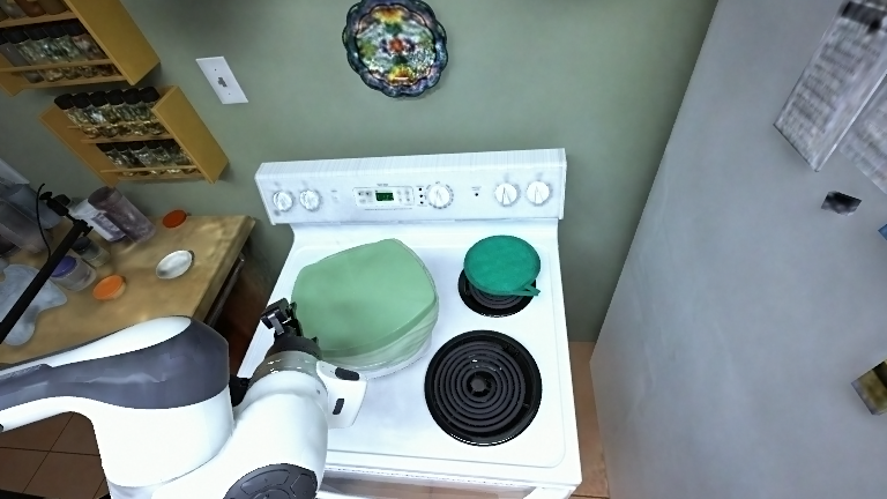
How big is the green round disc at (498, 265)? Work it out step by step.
Real size ≈ 19.2 cm
Opposite edges: (463, 265), (540, 265)
Size in the image = 540 - 463 = 77 px
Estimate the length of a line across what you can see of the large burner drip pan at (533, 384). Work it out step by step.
Real size ≈ 24.5 cm
Opposite edges: (441, 346), (525, 430)
Size in the image = √((525 - 441)² + (430 - 346)²) = 119 px
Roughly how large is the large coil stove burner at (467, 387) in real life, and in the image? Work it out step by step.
Real size ≈ 18.7 cm
Opposite edges: (435, 393), (524, 379)
Size in the image = √((524 - 435)² + (393 - 379)²) = 90 px
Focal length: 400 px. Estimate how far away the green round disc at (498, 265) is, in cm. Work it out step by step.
Distance from the camera = focal length × real size / size in the image = 400 × 19.2 / 77 = 99.7 cm
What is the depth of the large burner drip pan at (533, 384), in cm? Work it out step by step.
Distance from the camera = focal length × real size / size in the image = 400 × 24.5 / 119 = 82.4 cm
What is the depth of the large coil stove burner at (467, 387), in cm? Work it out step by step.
Distance from the camera = focal length × real size / size in the image = 400 × 18.7 / 90 = 83.1 cm
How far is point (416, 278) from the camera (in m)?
0.757
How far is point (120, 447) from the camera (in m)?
0.301
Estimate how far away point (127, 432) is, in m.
0.298
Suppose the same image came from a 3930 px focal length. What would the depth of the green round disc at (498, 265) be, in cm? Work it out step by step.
Distance from the camera = focal length × real size / size in the image = 3930 × 19.2 / 77 = 979.9 cm
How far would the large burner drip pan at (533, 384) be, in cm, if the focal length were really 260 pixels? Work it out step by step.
Distance from the camera = focal length × real size / size in the image = 260 × 24.5 / 119 = 53.5 cm
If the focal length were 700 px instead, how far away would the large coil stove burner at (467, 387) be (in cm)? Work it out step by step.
Distance from the camera = focal length × real size / size in the image = 700 × 18.7 / 90 = 145.4 cm
